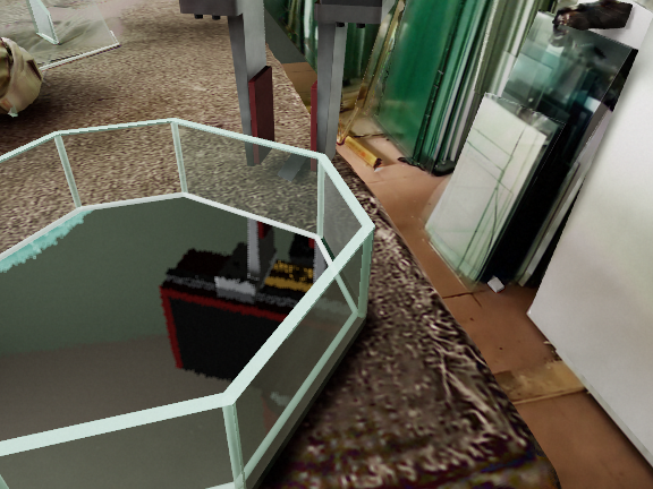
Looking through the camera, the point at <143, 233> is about 208mm away.
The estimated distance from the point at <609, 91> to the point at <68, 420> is 1231mm.
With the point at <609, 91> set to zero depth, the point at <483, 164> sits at 236mm.
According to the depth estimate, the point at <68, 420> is 137mm from the camera.
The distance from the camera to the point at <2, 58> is 293mm.
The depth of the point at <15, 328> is 163mm.
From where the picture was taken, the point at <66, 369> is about 151mm away.
